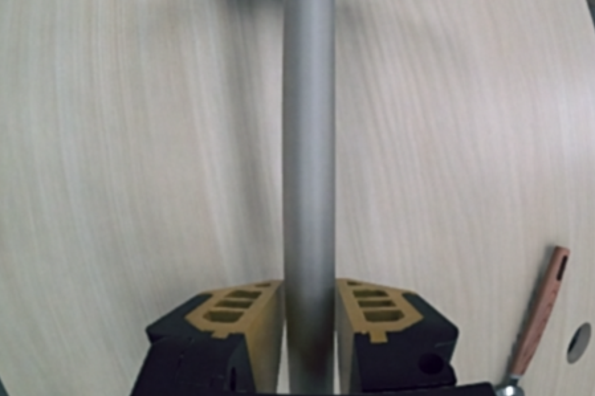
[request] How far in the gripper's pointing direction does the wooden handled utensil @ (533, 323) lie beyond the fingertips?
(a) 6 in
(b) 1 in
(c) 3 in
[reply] (c)
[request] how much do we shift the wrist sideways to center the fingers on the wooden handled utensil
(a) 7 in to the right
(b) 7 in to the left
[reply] (a)
